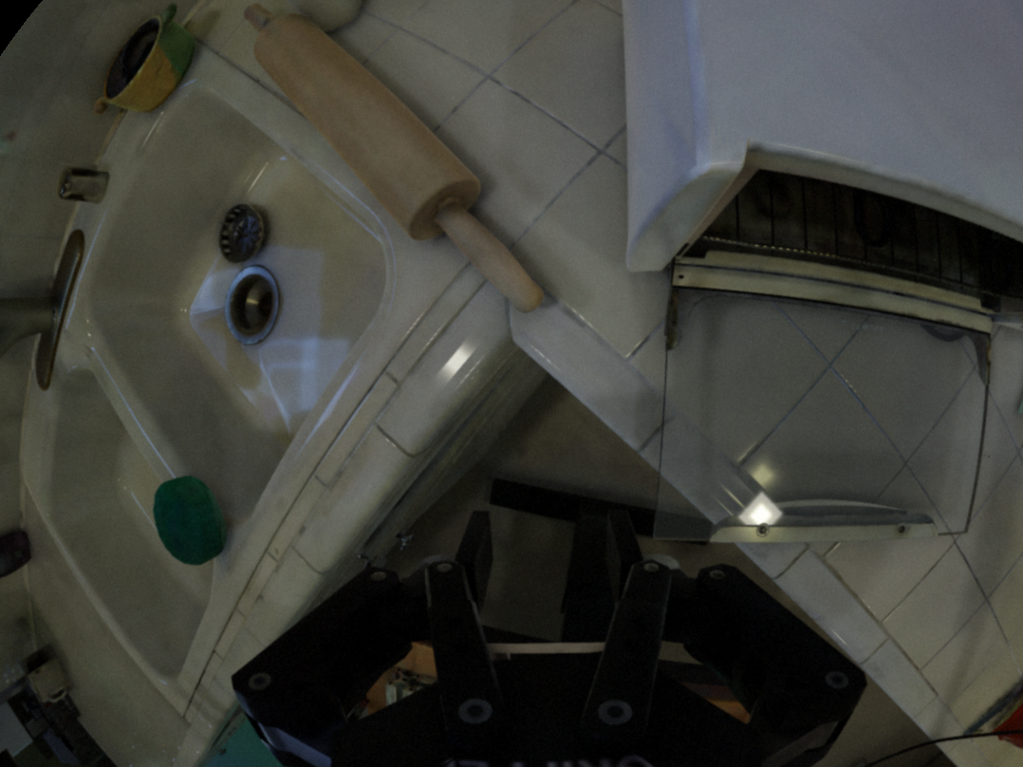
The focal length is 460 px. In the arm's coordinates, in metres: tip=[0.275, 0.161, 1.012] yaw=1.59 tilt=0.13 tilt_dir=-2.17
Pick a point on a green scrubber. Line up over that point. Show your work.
Green scrubber: at (179, 524)
Spot straight below the gripper: (597, 371)
Offset right in the image ≈ -0.409 m
Offset up in the image ≈ -0.091 m
Image right, in the arm's axes = (cos(yaw), sin(yaw)) = (cos(1.59), sin(1.59)) = (-0.019, 1.000)
Image up, in the arm's axes = (-sin(yaw), cos(yaw)) = (-1.000, -0.019)
Move = offset right · image right + offset up · image up = -0.409 · (-0.019, 1.000) + (-0.091) · (-1.000, -0.019) = (0.099, -0.407) m
New position = tip + move = (0.275, 0.161) + (0.099, -0.407) = (0.374, -0.246) m
Length of the move = √(0.099² + (-0.407)²) = 0.419 m
Already lined up (within 0.02 m)? 0.419 ≥ 0.02, so no
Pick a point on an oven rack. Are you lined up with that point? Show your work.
Oven rack: at (956, 282)
Spot straight below the gripper: (597, 371)
Offset right in the image ≈ 0.247 m
Offset up in the image ≈ 0.124 m
Image right, in the arm's axes = (cos(yaw), sin(yaw)) = (cos(1.59), sin(1.59)) = (-0.019, 1.000)
Image up, in the arm's axes = (-sin(yaw), cos(yaw)) = (-1.000, -0.019)
Move = offset right · image right + offset up · image up = 0.247 · (-0.019, 1.000) + 0.124 · (-1.000, -0.019) = (-0.129, 0.245) m
New position = tip + move = (0.275, 0.161) + (-0.129, 0.245) = (0.146, 0.406) m
Length of the move = √((-0.129)² + 0.245²) = 0.277 m
Lined up (within 0.02 m)? 0.277 ≥ 0.02, so no
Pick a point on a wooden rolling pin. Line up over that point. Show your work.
Wooden rolling pin: at (392, 131)
Spot straight below the gripper: (597, 371)
Offset right in the image ≈ -0.113 m
Offset up in the image ≈ 0.217 m
Image right, in the arm's axes = (cos(yaw), sin(yaw)) = (cos(1.59), sin(1.59)) = (-0.019, 1.000)
Image up, in the arm's axes = (-sin(yaw), cos(yaw)) = (-1.000, -0.019)
Move = offset right · image right + offset up · image up = -0.113 · (-0.019, 1.000) + 0.217 · (-1.000, -0.019) = (-0.215, -0.117) m
New position = tip + move = (0.275, 0.161) + (-0.215, -0.117) = (0.060, 0.044) m
Length of the move = √((-0.215)² + (-0.117)²) = 0.245 m
Already lined up (within 0.02 m)? 0.245 ≥ 0.02, so no
